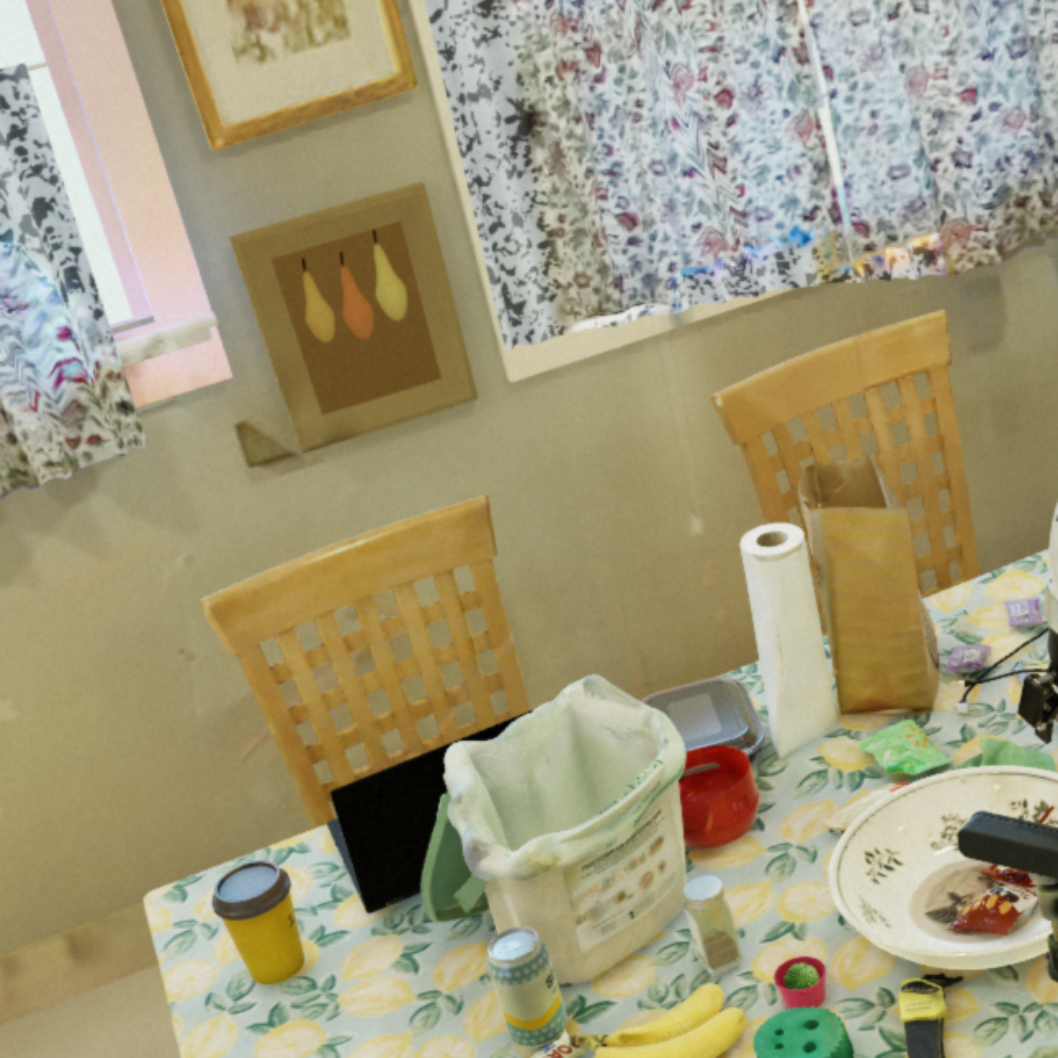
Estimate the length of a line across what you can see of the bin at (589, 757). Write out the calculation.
True size ≈ 28.4 cm
Edge pixels: (440, 802), (684, 849)
Size in pixels = √((684 − 440)² + (849 − 802)²) = 248 px
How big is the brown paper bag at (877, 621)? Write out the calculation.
True size ≈ 33.6 cm
Edge pixels: (848, 461), (895, 716)
Size in pixels = √((895 − 848)² + (716 − 461)²) = 259 px
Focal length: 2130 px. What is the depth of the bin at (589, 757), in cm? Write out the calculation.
Depth = focal length × true size / size in pixels = 2130 × 28.4 / 248 = 243.9 cm
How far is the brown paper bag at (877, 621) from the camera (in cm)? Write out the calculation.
Depth = focal length × true size / size in pixels = 2130 × 33.6 / 259 = 276.3 cm
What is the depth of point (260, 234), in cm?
343.1
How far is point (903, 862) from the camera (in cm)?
243.0
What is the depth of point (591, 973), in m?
2.37
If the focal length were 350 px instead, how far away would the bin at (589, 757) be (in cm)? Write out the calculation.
Depth = focal length × true size / size in pixels = 350 × 28.4 / 248 = 40.1 cm
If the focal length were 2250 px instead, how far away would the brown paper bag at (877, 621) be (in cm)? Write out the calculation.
Depth = focal length × true size / size in pixels = 2250 × 33.6 / 259 = 291.9 cm
